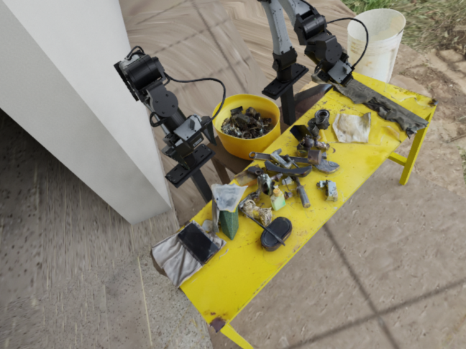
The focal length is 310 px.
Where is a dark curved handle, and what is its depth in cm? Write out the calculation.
Location: (303, 171)
Edge pixels: (265, 167), (311, 171)
Size in pixels = sqrt((311 - 265)**2 + (171 - 167)**2) = 46 px
Real size ~ 15.6 cm
Distance = focal length * real size / size in pixels = 310 * 15.6 / 46 = 105.1 cm
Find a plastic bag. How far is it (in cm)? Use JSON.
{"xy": [353, 131], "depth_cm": 111.8}
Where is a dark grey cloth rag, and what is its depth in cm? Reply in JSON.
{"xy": [398, 116], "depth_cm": 109.9}
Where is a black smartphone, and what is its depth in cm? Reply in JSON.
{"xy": [195, 239], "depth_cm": 105.1}
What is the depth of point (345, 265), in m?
1.40
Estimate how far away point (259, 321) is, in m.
1.38
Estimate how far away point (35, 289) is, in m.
1.76
